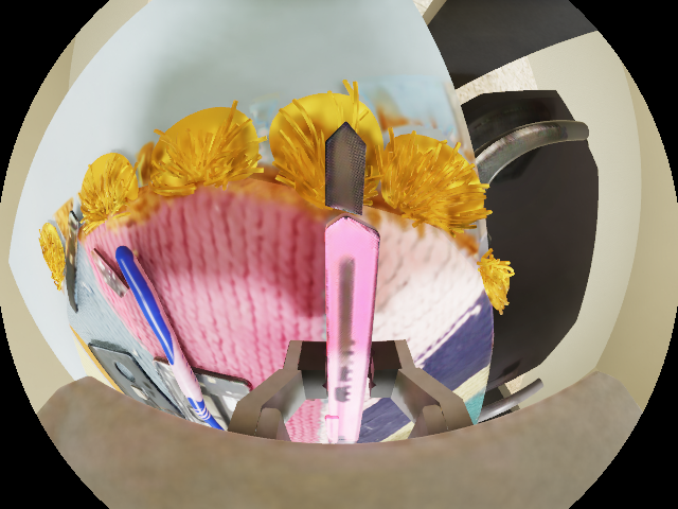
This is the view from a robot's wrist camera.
Question: Who's closer to the camera, the pink utility knife near 356,268 or the point at 144,373?
Answer: pink utility knife near 356,268

Question: distance from camera to the point at 73,217 (centimetres)? Number only.
Answer: 8.0

Question: Less than 7 centimeters between the lens and the point at 426,480?
Answer: yes

Question: Does the point at 433,491 lie farther from the camera than the point at 334,305?
Answer: no

Question: Let me check the distance from the pink utility knife near 356,268 to the point at 433,491. Use centimetres. Number only.
Answer: 6.1

